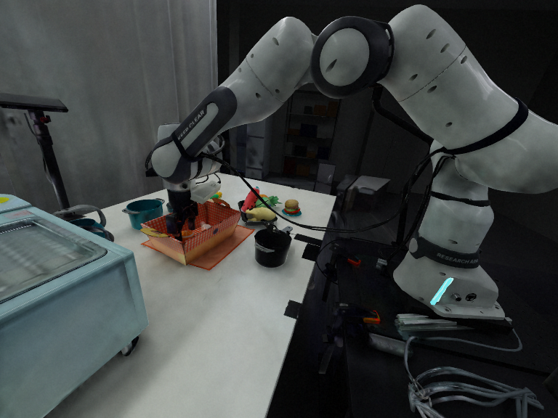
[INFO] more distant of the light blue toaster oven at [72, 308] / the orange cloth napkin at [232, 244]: The orange cloth napkin
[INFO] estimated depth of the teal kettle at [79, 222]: 65.5 cm
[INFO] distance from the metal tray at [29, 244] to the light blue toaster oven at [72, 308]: 16.3 cm
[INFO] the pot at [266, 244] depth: 71.4 cm
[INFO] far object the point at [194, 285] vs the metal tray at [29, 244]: The point at [194, 285]
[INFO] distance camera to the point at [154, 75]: 106.4 cm
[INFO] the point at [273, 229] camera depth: 50.6 cm
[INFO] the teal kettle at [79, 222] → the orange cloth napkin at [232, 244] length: 48.2 cm
